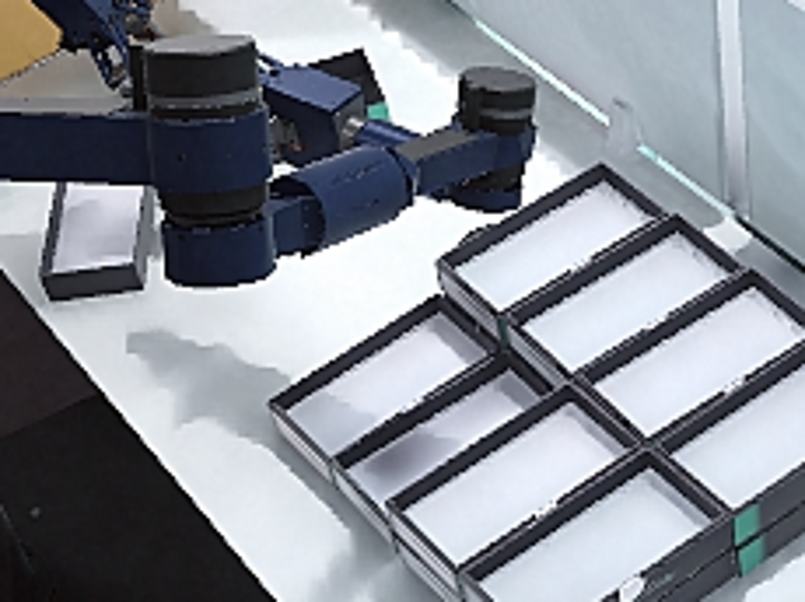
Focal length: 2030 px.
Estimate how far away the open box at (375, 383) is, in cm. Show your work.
Real size ≈ 20.8 cm
Edge pixels: (297, 449), (461, 313)
Apparent size = √((461 − 297)² + (449 − 313)²) = 213 px
Depth = focal length × real size ÷ apparent size = 2030 × 20.8 ÷ 213 = 198.2 cm
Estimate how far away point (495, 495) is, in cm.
173.4
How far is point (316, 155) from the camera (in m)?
1.755
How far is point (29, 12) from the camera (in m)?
2.191
